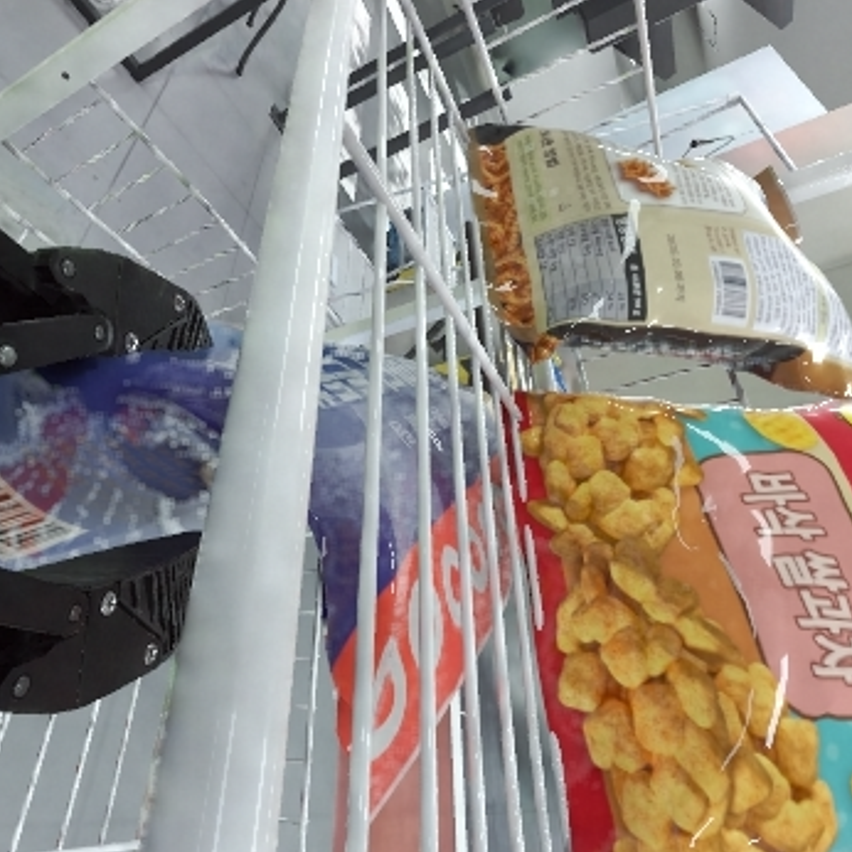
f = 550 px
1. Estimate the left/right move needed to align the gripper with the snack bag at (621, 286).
Right: 15.5 centimetres.
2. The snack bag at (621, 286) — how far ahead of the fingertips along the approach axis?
Approx. 3.4 centimetres.
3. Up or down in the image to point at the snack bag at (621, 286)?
Up.
